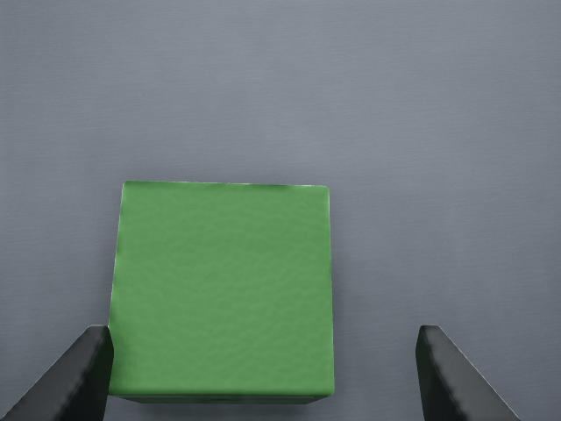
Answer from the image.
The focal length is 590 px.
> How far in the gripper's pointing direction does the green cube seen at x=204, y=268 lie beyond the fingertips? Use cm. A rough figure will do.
~3 cm
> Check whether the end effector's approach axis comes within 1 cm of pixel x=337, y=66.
Nope
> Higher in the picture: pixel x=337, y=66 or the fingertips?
Pixel x=337, y=66
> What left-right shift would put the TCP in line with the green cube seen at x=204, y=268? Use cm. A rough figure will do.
Left by 2 cm
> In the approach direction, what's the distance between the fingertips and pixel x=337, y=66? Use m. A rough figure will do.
~0.15 m
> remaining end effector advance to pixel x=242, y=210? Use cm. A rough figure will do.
~4 cm
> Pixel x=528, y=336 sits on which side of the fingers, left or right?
Right
